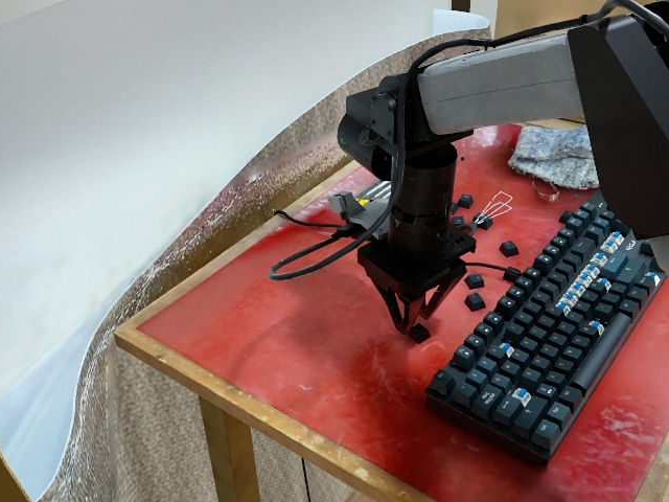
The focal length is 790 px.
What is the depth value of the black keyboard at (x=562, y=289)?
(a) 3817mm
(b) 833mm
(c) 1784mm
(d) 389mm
b

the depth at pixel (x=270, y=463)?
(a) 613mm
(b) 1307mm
b

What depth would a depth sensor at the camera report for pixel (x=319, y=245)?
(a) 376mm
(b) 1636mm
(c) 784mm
c

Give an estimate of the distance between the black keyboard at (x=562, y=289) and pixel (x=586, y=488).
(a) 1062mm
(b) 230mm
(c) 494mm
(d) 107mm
b

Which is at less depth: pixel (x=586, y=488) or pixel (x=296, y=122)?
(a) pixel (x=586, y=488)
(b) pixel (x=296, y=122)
a

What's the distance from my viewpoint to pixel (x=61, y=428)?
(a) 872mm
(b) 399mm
a

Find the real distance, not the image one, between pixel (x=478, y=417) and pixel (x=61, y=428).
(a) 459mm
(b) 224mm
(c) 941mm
a

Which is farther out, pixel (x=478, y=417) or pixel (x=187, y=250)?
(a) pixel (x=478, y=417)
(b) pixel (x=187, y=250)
b

